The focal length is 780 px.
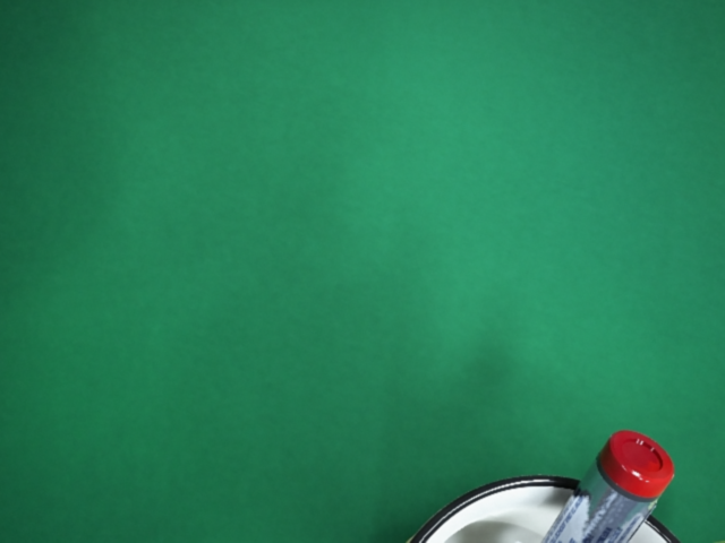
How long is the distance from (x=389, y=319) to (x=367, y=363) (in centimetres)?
2.1

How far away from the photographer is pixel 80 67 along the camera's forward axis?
344 mm

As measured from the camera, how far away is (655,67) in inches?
14.63

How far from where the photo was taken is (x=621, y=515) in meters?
0.187

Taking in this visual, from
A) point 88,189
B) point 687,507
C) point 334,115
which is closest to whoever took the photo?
point 687,507

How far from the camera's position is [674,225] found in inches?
13.49

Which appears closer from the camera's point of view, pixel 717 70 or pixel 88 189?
pixel 88 189

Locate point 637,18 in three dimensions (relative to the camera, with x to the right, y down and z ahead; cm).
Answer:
(13.5, -12.4, 38.1)

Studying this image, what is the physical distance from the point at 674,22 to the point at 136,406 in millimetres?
308

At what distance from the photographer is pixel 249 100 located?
0.350 metres

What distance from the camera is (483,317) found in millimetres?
321

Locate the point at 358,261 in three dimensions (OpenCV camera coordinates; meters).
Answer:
(-0.002, -0.004, 0.326)

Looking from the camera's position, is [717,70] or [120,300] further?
[717,70]

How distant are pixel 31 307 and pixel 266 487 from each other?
0.117m

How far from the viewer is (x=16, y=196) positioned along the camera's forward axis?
1.062 ft

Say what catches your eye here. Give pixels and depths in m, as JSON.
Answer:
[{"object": "marker", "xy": [616, 514], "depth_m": 0.188}]

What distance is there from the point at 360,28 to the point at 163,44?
92 millimetres

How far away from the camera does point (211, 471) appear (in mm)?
291
